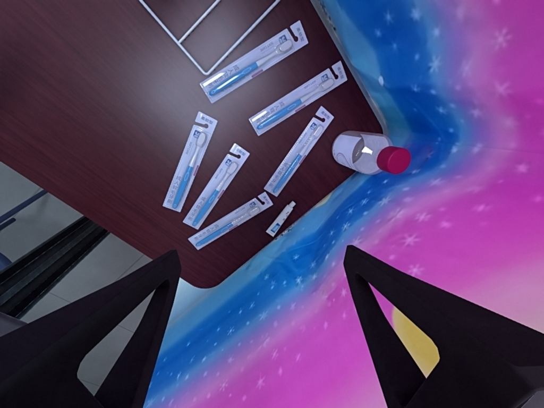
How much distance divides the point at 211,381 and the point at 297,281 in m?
0.230

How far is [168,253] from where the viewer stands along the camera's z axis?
0.104m

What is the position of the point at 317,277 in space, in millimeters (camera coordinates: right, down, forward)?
(82, 131, 383)

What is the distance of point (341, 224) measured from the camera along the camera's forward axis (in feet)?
1.343

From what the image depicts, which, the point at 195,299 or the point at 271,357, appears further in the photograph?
the point at 195,299

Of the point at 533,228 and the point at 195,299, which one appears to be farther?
the point at 195,299

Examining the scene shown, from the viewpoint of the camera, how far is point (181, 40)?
38.3cm

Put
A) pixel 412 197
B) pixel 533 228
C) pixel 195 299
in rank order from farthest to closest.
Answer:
pixel 195 299 → pixel 412 197 → pixel 533 228

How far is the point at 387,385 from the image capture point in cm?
8.2

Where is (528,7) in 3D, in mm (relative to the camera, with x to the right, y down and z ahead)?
(219, -168, 183)

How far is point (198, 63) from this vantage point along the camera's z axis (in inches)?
15.90

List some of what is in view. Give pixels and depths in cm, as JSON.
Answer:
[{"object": "clear bottle", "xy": [368, 146], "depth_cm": 39.5}, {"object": "blue toothbrush packet", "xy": [216, 88], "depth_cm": 41.4}]

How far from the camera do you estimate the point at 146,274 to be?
83mm

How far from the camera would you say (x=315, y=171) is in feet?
1.720

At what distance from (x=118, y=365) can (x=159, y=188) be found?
1.468 feet

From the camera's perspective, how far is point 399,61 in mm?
338

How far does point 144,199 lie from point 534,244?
23.72 inches

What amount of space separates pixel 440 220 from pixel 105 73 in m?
0.583
